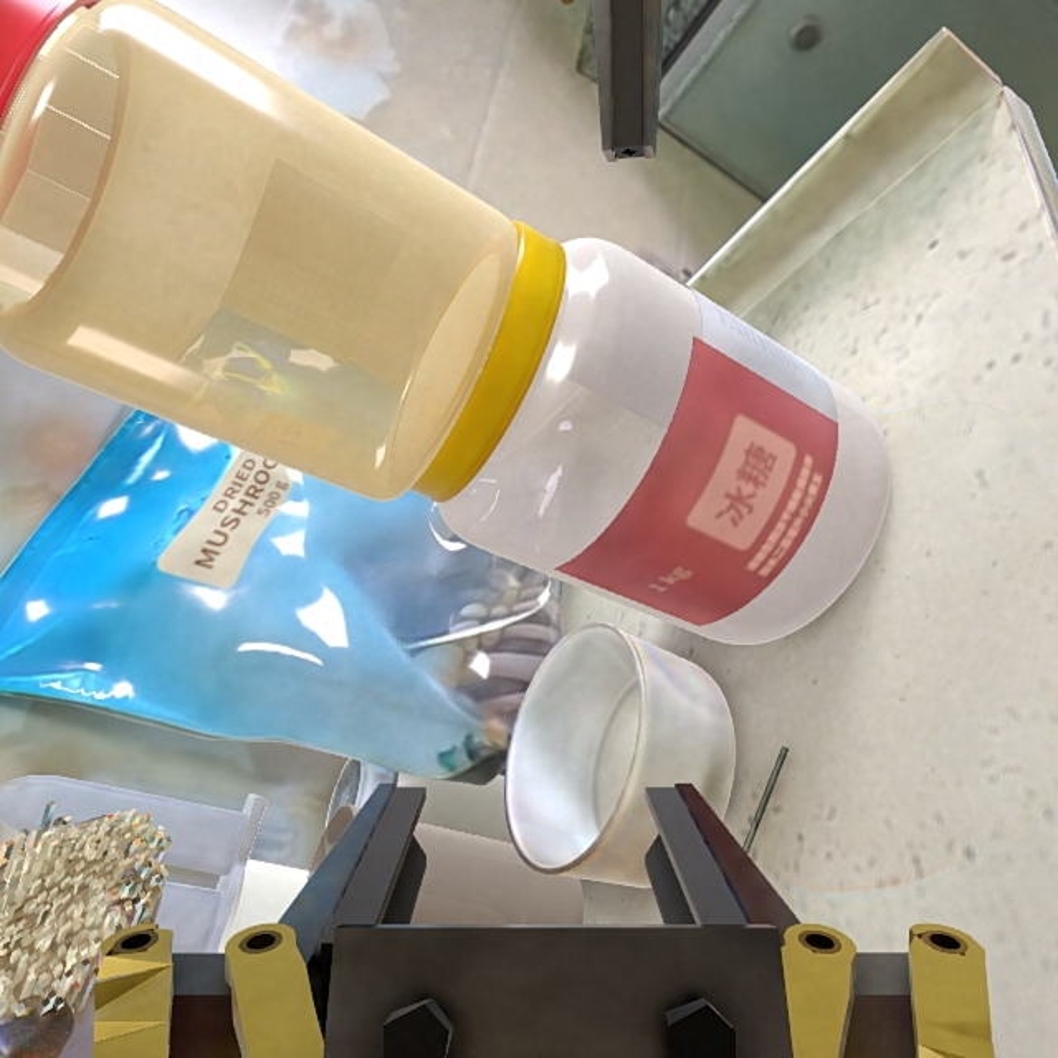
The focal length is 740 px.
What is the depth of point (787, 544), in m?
0.295
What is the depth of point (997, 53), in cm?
97.9
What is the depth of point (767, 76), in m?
1.041
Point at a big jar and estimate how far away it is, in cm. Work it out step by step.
Location: (696, 521)
Opposite edges: (618, 603), (750, 325)
Size in pixels = √((750 − 618)² + (603 − 325)²) = 308 px
True size ≈ 12.5 cm
Distance from the camera = focal length × true size ÷ size in pixels = 740 × 12.5 ÷ 308 = 30.0 cm
